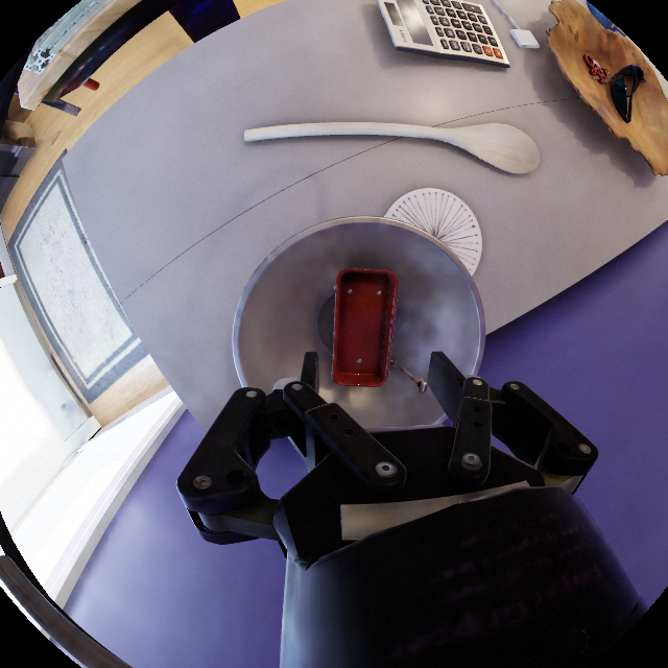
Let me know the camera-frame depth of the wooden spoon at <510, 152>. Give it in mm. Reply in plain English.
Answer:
The camera is separated from the wooden spoon at <510, 152> by 217 millimeters.
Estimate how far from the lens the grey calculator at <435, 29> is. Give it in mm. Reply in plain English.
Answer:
Relative to the camera, the grey calculator at <435, 29> sits at a depth of 160 millimeters.
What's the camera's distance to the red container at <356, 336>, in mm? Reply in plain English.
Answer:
By my estimate, the red container at <356, 336> is 252 millimeters from the camera.
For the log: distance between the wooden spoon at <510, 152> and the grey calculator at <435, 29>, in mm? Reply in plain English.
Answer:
Measured in 3D, the distance from the wooden spoon at <510, 152> to the grey calculator at <435, 29> is 156 millimeters.
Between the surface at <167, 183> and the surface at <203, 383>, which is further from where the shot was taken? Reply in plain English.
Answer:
Of the surface at <203, 383> and the surface at <167, 183>, the camera is farther from the surface at <203, 383>.
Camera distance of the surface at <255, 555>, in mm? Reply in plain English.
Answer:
The surface at <255, 555> sits 196 millimeters from the camera.
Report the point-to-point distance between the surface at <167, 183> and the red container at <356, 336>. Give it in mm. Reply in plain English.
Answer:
Going straight from the surface at <167, 183> to the red container at <356, 336> covers 241 millimeters.
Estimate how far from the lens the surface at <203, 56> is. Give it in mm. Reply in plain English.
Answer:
The picture puts the surface at <203, 56> at a depth of 178 millimeters.
